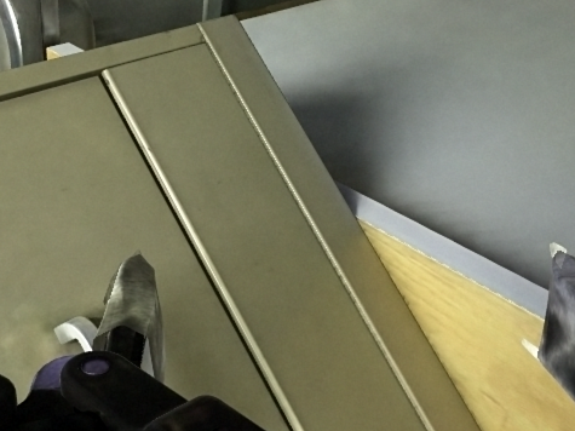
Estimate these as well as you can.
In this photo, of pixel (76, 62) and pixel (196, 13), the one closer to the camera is pixel (76, 62).
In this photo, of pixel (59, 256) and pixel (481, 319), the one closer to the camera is pixel (59, 256).
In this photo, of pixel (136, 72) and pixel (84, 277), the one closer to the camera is pixel (84, 277).
